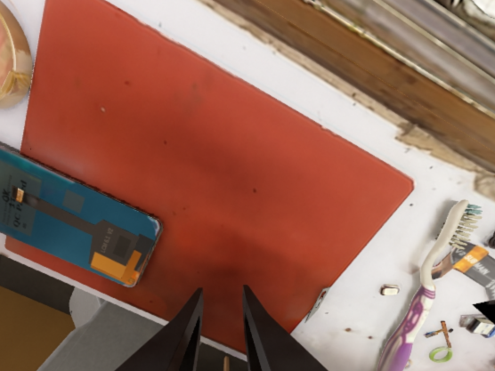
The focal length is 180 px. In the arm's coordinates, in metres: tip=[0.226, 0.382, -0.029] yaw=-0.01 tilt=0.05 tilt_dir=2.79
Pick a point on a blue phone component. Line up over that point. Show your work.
Blue phone component: at (30, 213)
Going straight down, the gripper lands at: (225, 263)
Gap right in the picture ~ -0.143 m
Gap up in the picture ~ 0.042 m
Picture right, in the arm's axes = (cos(yaw), sin(yaw)) = (cos(-0.01), sin(-0.01)) = (1.000, -0.010)
Picture up, in the arm's axes = (-sin(yaw), cos(yaw)) = (0.010, 1.000)
Move = gap right * picture right + gap up * picture up = -0.143 * (1.000, -0.010) + 0.042 * (0.010, 1.000) = (-0.143, 0.043) m
Target = tip + move = (0.226, 0.382) + (-0.143, 0.043) = (0.083, 0.425) m
Length of the move = sqrt((-0.143)**2 + 0.043**2) = 0.149 m
Lined up before the move (within 0.02 m)? 0.149 >= 0.02, so no
